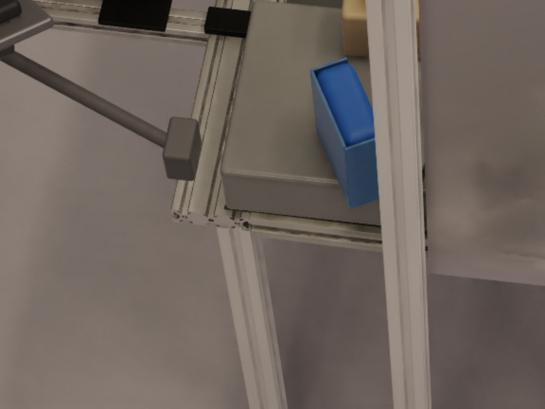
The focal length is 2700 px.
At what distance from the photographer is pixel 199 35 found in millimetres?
3128

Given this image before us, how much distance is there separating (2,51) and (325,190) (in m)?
0.415

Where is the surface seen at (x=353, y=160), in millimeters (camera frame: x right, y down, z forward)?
(84, -46, 2807)

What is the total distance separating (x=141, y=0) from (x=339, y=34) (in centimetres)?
27.0

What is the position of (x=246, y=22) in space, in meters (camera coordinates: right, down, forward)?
(-0.030, -0.210, 3.112)

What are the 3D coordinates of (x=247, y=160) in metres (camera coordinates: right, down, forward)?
(-0.027, -0.048, 2.932)

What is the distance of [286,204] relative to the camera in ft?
9.738

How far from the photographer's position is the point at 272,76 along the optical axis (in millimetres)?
2983

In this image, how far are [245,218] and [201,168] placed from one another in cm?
8.2

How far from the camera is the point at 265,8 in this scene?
302.7cm

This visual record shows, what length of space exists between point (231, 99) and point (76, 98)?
36.2cm

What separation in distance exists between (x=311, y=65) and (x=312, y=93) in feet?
0.392

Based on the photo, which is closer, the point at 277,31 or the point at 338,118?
the point at 338,118

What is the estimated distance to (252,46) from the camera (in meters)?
3.003

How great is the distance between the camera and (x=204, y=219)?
3.022m

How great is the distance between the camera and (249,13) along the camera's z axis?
3117 millimetres

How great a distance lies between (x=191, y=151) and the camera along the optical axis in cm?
278.4

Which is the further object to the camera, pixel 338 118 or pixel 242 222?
pixel 242 222

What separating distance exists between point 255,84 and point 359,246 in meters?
0.216

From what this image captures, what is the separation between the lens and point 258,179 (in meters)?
2.928
